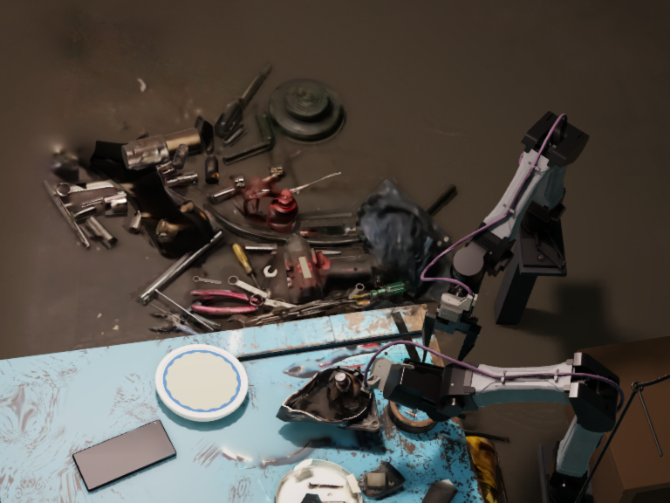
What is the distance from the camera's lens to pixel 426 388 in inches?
136.48

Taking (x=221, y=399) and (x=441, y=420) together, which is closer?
(x=441, y=420)

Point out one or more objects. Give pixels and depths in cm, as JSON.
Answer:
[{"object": "broken metal housing", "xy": [345, 397], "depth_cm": 368.1}, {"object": "phone", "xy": [133, 451], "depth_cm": 367.0}]

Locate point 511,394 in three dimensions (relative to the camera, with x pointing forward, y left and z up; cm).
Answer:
(340.3, -30.9, -25.0)

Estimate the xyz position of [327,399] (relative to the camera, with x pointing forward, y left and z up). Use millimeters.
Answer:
(3752, 14, -285)

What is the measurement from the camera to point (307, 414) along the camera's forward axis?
3682 mm

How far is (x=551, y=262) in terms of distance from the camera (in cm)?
400.9

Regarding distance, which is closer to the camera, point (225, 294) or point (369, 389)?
point (369, 389)

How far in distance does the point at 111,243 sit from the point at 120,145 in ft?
0.83

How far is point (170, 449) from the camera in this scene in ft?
12.08

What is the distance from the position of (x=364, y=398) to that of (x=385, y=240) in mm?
707

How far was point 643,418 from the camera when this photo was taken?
399.9 centimetres

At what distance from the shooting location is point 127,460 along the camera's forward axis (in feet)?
12.01

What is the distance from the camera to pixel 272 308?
4265 millimetres

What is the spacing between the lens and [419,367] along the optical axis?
357.9 cm

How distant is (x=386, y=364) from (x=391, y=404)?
0.22 meters

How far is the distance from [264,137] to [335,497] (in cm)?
112.7

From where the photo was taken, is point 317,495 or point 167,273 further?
point 167,273
